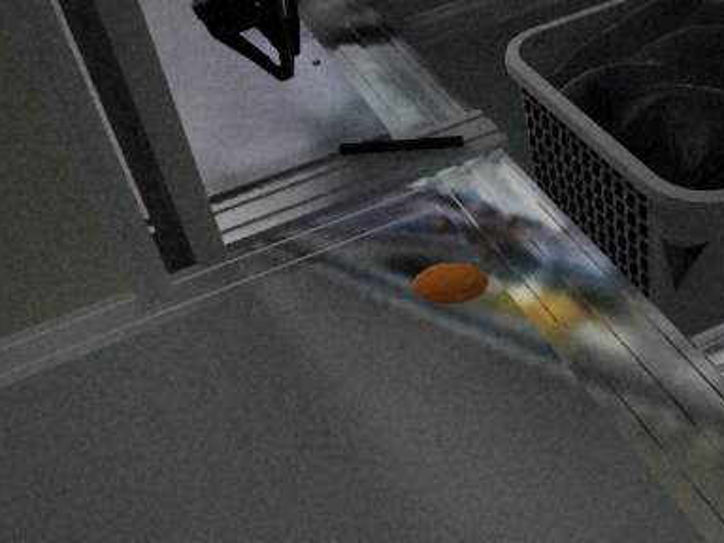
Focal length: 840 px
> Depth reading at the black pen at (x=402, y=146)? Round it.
~80cm.
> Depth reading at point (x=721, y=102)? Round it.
~79cm.
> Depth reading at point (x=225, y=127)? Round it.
~88cm.
